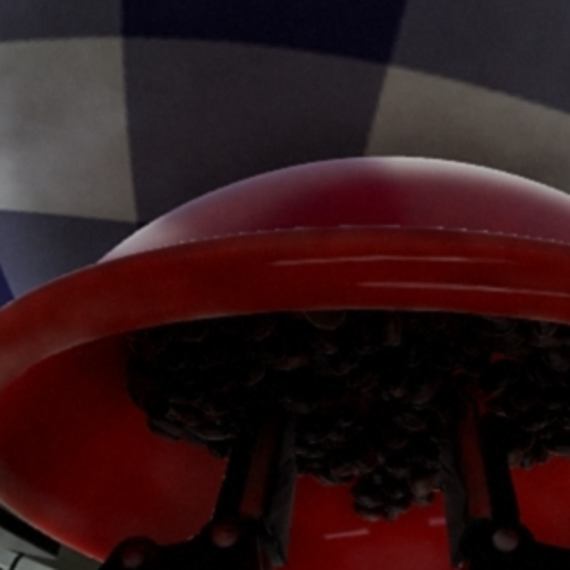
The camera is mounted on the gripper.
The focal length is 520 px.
Q1. Is pixel 488,202 located more distant from the camera compared to pixel 376,47? (yes/no)
A1. No.

Q2. Is pixel 259,363 out past 75 mm from the camera? (yes/no)
A2. Yes.

Q3. What's the distance from my viewpoint to pixel 118,174, in millimeters? Digits only.
A3. 99

Q4. So is pixel 429,131 further from the camera than 58 mm, would you say? (yes/no)
A4. Yes.

Q5. depth from camera for pixel 36,93
Measure in millimeters. Digits only.
A5. 87

